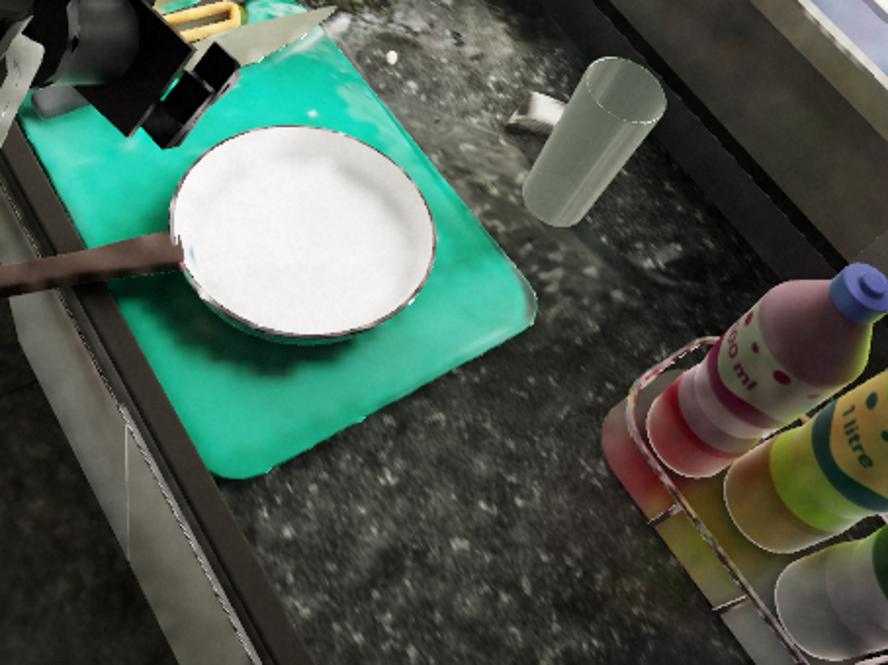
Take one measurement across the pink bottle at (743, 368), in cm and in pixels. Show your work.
Actual size ≈ 6.7 cm
Edges: (717, 340), (793, 420)
Size in pixels = √((793 − 717)² + (420 − 340)²) = 110 px
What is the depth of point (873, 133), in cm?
71.8
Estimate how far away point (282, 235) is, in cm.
68.2
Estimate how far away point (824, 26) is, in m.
0.73
